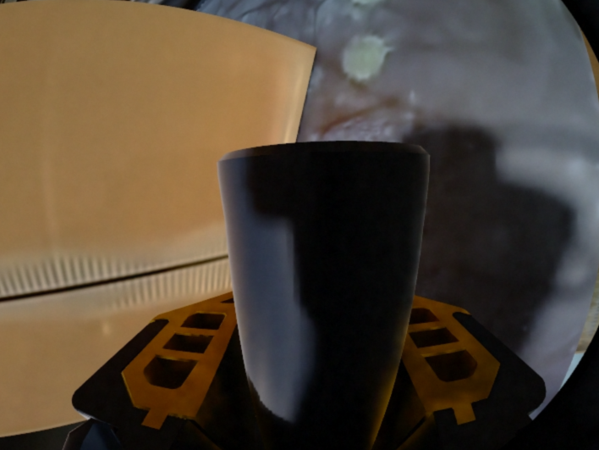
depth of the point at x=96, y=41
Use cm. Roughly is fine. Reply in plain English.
Looking through the camera, the point at x=96, y=41 is about 9 cm away.
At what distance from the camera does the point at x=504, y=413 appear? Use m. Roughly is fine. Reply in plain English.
The range from the camera to the point at x=504, y=413 is 0.03 m.
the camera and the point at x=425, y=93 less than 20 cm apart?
Yes
